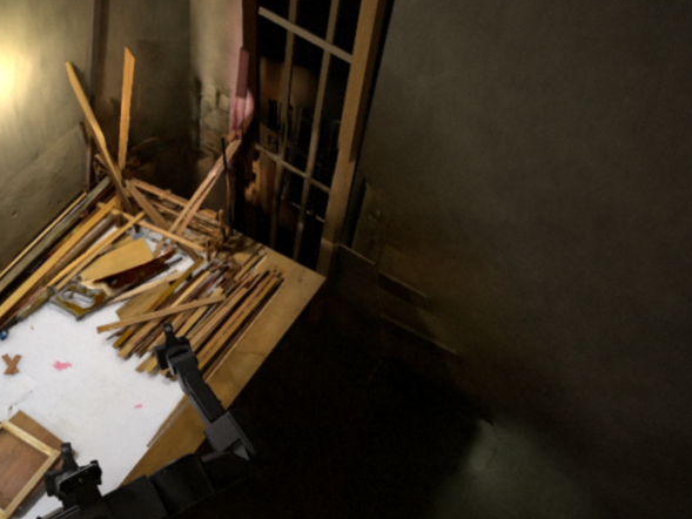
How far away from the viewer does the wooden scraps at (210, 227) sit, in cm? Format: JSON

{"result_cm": 290}

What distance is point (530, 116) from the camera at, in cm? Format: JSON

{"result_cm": 234}

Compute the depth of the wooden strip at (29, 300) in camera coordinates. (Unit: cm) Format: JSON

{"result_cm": 262}

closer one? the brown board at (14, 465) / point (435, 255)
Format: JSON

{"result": "brown board at (14, 465)"}

